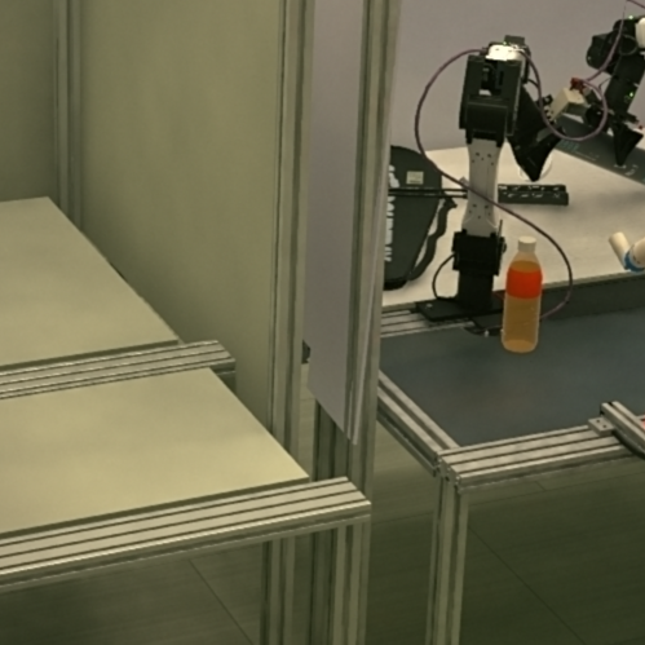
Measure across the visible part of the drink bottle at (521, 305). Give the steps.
True size ≈ 19.7 cm
Opposite edges: (518, 351), (527, 236)
Size in pixels = sqrt((527 - 518)^2 + (351 - 236)^2) = 115 px
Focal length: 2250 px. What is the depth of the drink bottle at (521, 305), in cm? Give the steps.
Depth = focal length * true size / size in pixels = 2250 * 19.7 / 115 = 385.4 cm
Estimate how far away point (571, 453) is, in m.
3.465
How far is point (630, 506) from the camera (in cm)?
491.0
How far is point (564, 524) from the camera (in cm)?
481.6
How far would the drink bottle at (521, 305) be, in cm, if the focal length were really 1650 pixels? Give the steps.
Depth = focal length * true size / size in pixels = 1650 * 19.7 / 115 = 282.7 cm
